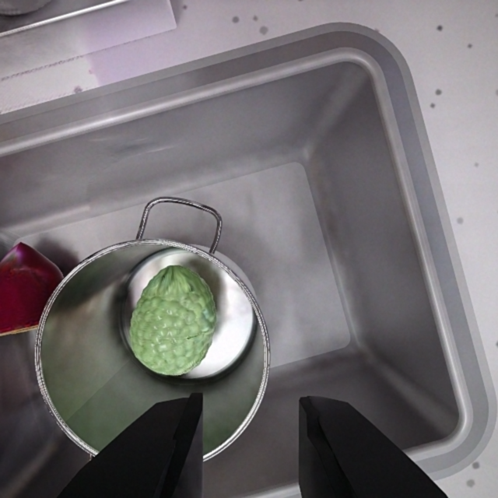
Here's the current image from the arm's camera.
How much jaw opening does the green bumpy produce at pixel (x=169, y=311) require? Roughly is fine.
Roughly 4 cm.
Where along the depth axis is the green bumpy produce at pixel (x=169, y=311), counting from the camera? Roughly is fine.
Roughly 13 cm.
